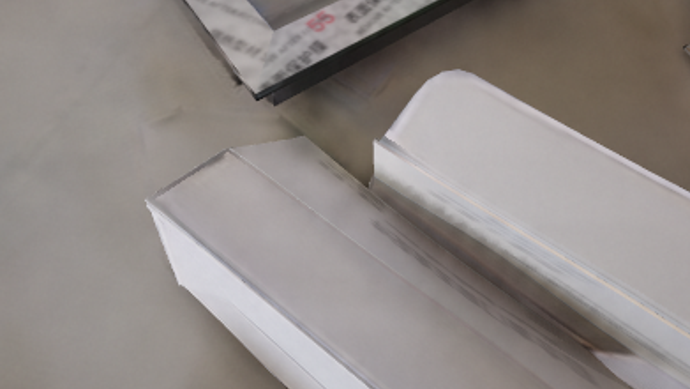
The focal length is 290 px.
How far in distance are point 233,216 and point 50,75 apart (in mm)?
278

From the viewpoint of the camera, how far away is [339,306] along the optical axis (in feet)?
0.332

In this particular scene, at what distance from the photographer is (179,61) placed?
0.805 feet

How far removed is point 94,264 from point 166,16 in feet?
0.791

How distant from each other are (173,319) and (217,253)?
11.8 centimetres

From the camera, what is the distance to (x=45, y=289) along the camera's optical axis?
170 millimetres

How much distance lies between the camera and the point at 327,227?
12.0 centimetres

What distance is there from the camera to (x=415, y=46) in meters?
0.280

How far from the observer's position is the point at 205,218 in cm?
10.4

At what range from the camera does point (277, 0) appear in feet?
0.934

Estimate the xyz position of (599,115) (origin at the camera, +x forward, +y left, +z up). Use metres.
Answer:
(0.271, -0.212, 0.068)

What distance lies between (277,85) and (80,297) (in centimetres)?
19.0

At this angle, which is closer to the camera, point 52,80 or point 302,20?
point 302,20

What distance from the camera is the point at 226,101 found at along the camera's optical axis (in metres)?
0.236

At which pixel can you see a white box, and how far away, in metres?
(403,359), 0.098 metres

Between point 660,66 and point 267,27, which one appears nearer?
point 267,27

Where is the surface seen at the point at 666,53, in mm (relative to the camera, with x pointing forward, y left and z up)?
(307, -299, 135)

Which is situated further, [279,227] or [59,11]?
[59,11]
